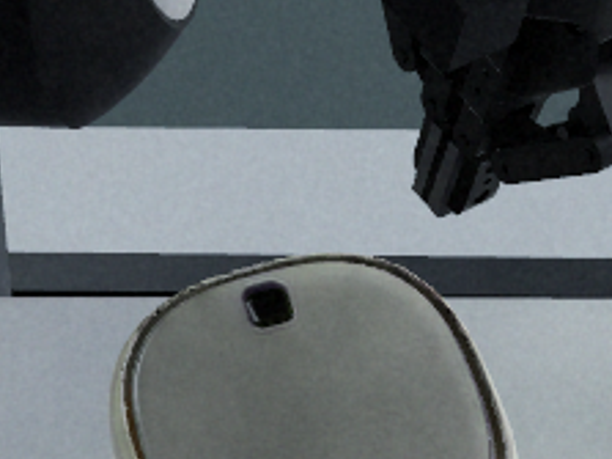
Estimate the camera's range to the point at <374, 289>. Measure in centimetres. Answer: 117 centimeters
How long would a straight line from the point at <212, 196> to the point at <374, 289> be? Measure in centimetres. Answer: 106 centimeters
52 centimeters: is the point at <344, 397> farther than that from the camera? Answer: yes
